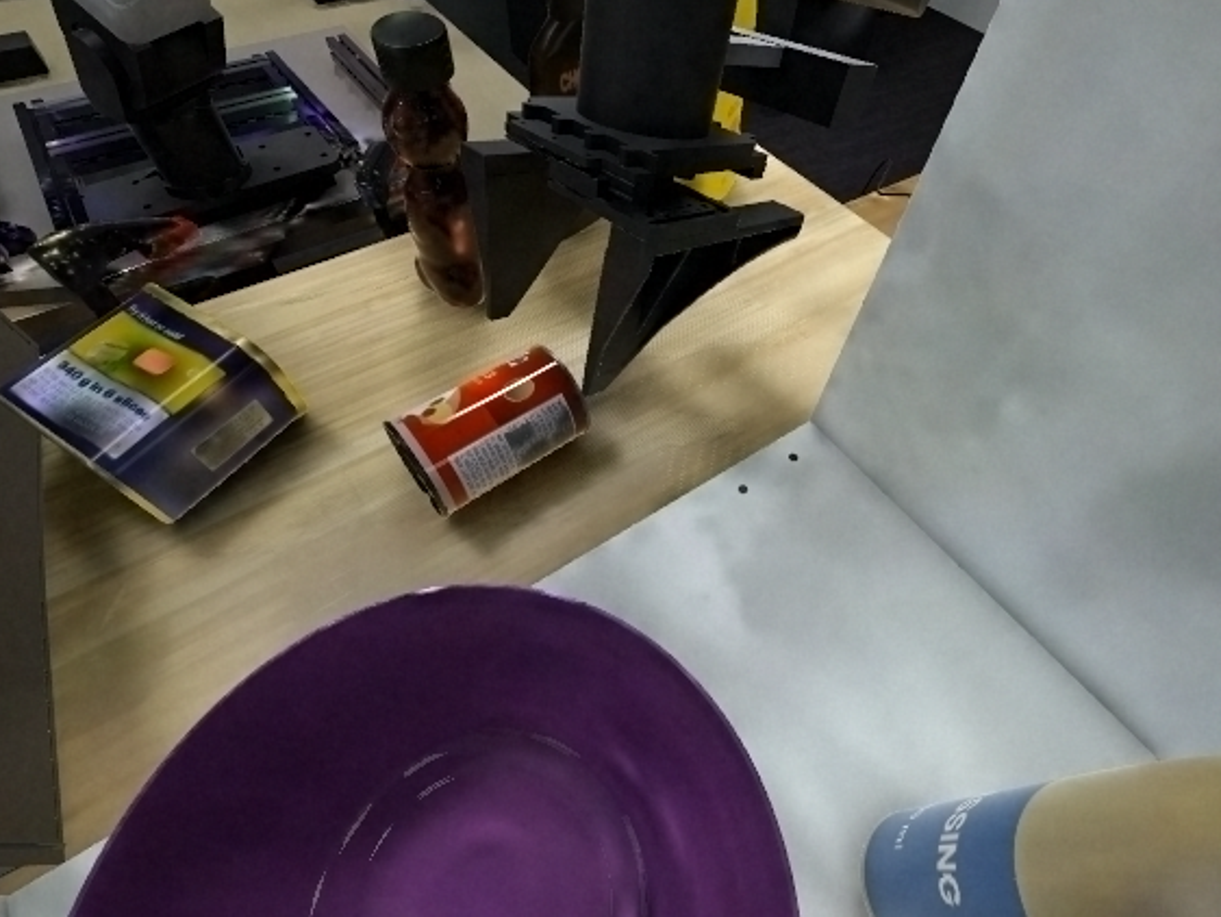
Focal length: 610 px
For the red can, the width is 5 cm.
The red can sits 28 cm from the camera.
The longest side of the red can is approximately 9 cm.
